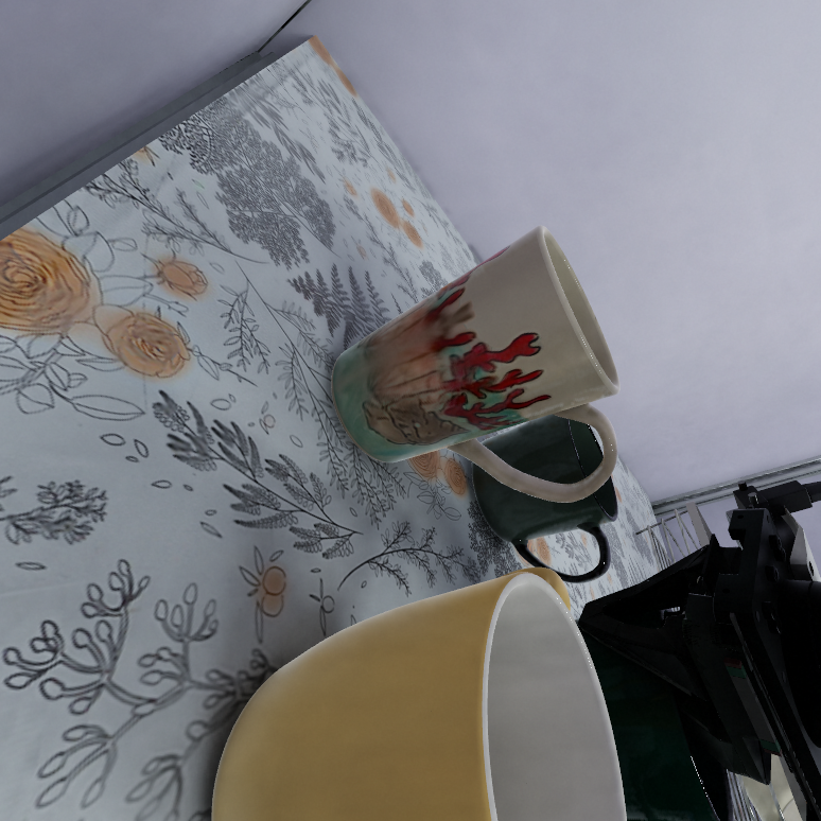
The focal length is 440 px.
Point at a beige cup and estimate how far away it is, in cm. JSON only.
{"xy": [494, 369], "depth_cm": 19.9}
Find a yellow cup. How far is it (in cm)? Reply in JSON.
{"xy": [384, 758], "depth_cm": 9.7}
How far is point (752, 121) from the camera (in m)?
0.502
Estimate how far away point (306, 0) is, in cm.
40.5
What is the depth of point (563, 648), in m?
0.151
